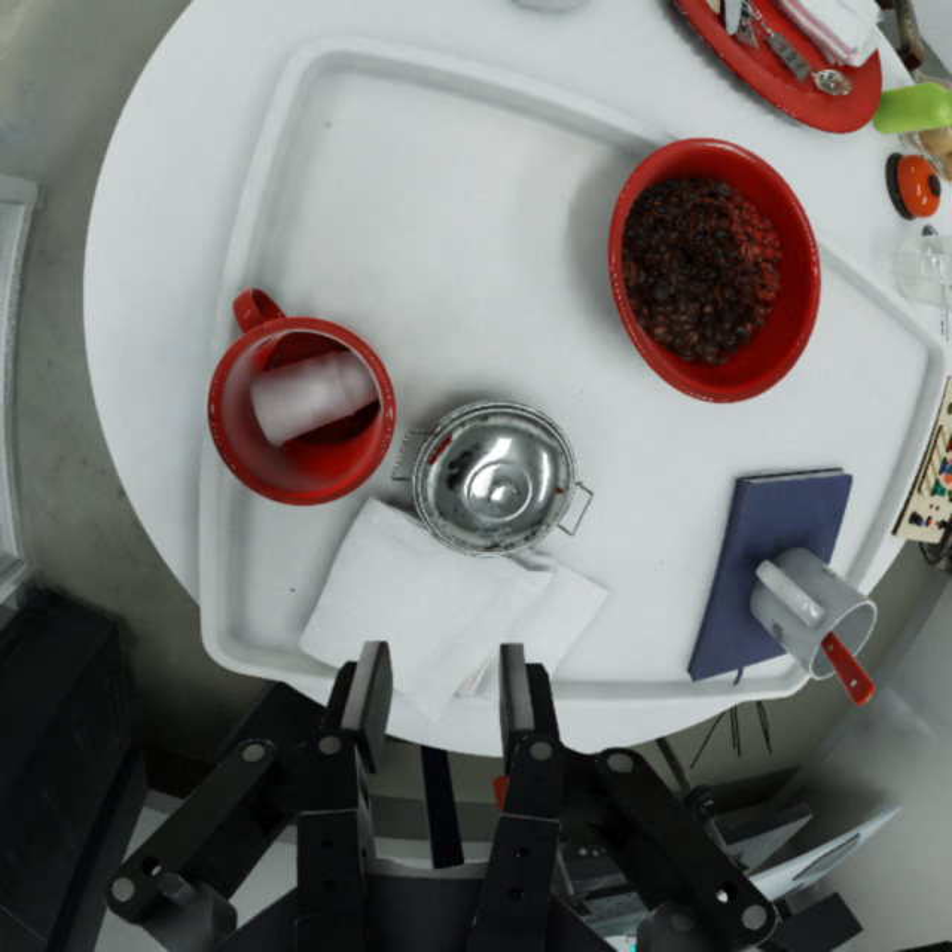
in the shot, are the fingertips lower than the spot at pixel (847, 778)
no
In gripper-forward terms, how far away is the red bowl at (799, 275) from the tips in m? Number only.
0.171
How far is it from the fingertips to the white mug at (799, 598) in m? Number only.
0.297
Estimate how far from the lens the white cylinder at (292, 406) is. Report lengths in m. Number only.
0.243
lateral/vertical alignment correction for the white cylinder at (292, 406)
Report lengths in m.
left by 0.089, then up by 0.053
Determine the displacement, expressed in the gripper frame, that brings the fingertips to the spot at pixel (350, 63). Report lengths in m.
left by 0.065, then up by 0.261, then forward by 0.167
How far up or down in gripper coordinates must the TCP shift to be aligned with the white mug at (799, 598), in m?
down by 0.087
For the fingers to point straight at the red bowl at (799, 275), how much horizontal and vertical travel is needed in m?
right by 0.228, then up by 0.140
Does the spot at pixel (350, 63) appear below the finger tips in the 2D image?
no
